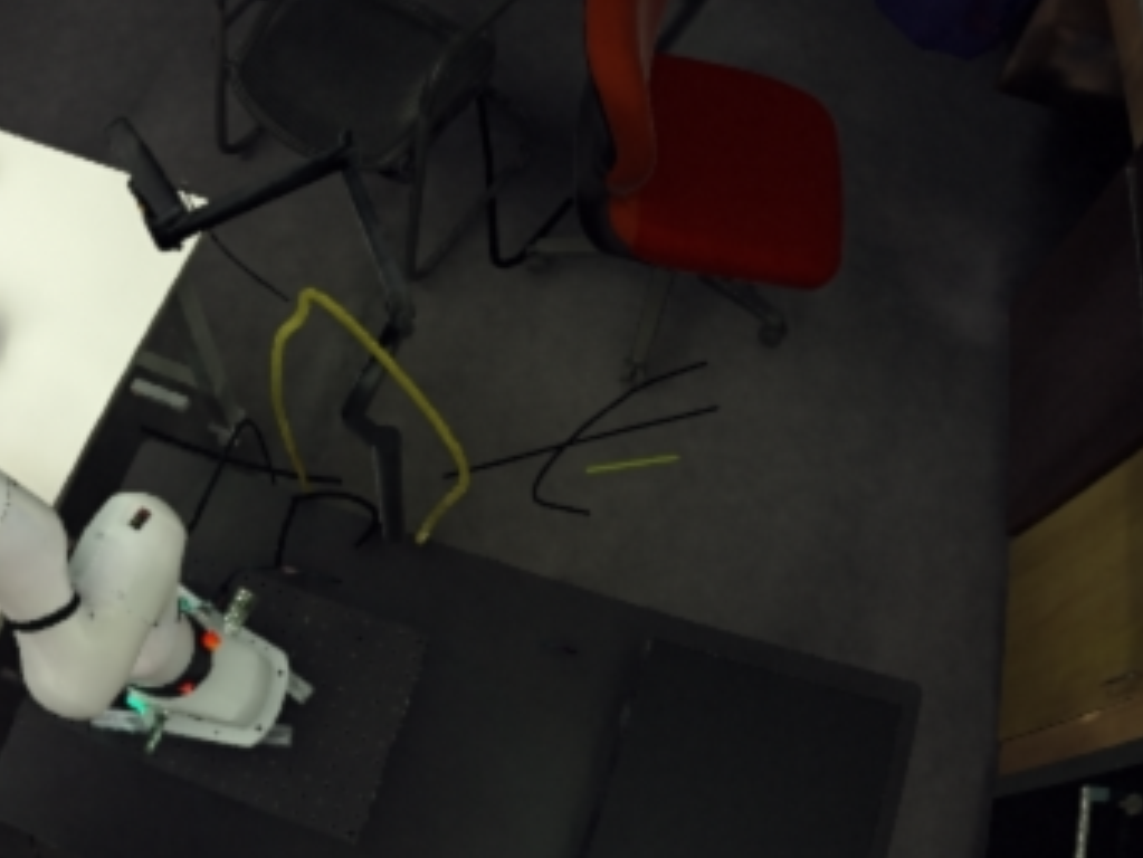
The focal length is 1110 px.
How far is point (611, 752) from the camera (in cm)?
136.7
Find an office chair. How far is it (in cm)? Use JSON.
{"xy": [749, 139], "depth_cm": 225.5}
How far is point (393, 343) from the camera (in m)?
1.311
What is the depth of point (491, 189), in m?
2.696
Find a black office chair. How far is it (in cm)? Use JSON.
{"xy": [400, 82], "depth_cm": 231.8}
